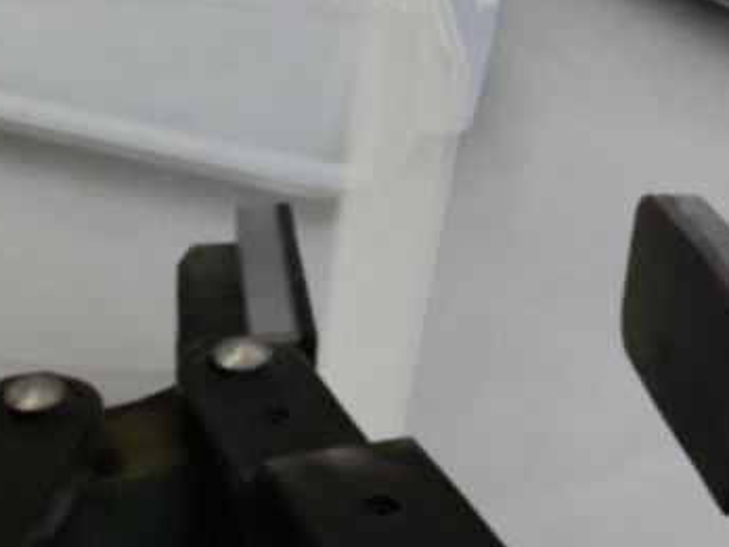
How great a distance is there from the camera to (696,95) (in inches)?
13.62

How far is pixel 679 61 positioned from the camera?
0.353 metres

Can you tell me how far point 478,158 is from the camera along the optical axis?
32.6cm

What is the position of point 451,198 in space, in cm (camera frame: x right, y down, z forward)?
(1.9, -1.7, 31.7)

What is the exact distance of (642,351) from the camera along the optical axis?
0.169 m

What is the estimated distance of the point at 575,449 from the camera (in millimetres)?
279

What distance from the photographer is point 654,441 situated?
11.10 inches

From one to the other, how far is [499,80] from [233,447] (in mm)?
243

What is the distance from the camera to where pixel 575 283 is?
1.000 feet

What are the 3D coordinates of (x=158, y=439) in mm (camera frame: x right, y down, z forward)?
(-18, 15, 121)

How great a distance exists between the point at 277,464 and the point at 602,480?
18.3 cm

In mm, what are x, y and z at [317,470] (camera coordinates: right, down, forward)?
(-3, 14, 101)

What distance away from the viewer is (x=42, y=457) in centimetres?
10.9

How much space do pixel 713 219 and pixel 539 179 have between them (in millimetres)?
164

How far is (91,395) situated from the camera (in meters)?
0.117
